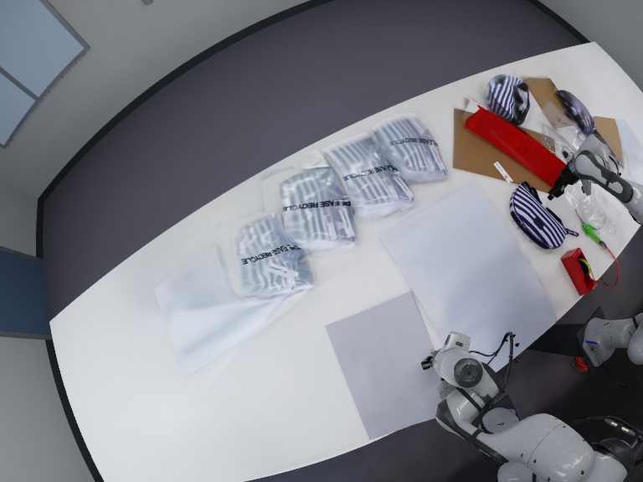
What is the width of the bagged striped pouch at (325, 225)?
A. 0.065 metres
B. 0.033 metres
C. 0.130 metres
D. 0.260 metres
Answer:
D.
